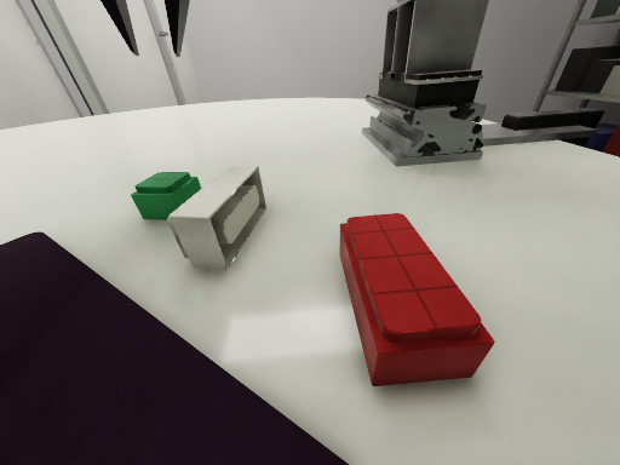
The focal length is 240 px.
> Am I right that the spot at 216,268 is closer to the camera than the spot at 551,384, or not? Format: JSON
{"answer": false}
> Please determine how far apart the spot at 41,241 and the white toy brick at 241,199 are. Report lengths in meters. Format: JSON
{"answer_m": 0.132}
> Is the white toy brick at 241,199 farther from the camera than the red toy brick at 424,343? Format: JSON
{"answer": true}
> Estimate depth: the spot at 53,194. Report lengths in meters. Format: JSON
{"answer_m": 0.221}
